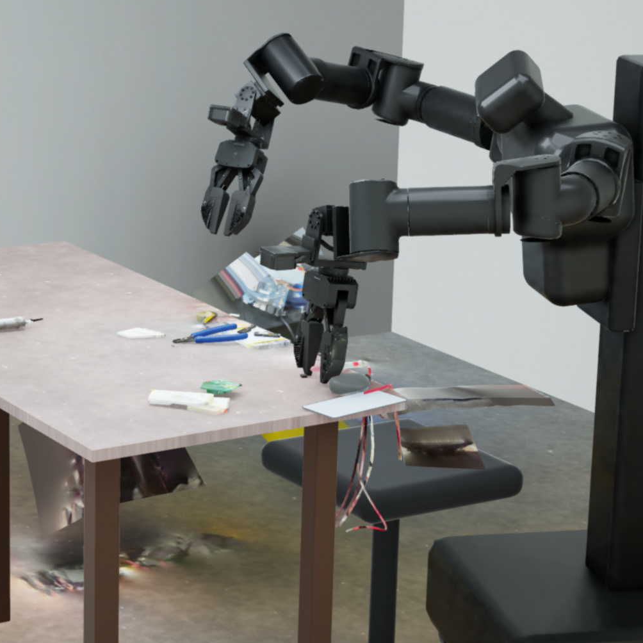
Prompt: Can you tell how far the blue handled pliers at (202, 338) is from the camera? Answer in a sentence.
Response: The depth at the blue handled pliers at (202, 338) is 3.84 m.

Prompt: How far is the dark bent sheet at (512, 396) from me, looking through this camera? Answer in a sentence.
Response: The camera is separated from the dark bent sheet at (512, 396) by 3.84 m.

Prompt: What's the camera's distance to the spot at (321, 275)? Answer in a sentence.
Response: Along the camera's viewing axis, the spot at (321, 275) is 3.60 m out.

Prompt: Estimate depth: the spot at (519, 626). Answer in a sentence.
Response: The camera is separated from the spot at (519, 626) by 4.02 m.

Prompt: Report the point-to-point distance between the blue handled pliers at (202, 338) and the dark bent sheet at (512, 396). Answer in a sentence.
Response: distance from the blue handled pliers at (202, 338) to the dark bent sheet at (512, 396) is roughly 0.53 m

Prompt: How far apart are the spot at (519, 626) and the spot at (335, 467) in real space, point to point? Answer in a sentence.
Response: The segment joining the spot at (519, 626) and the spot at (335, 467) has a length of 0.66 m.

Prompt: Would you say the spot at (623, 374) lies more than 2.3 m from where the camera is? (yes/no)
Response: yes

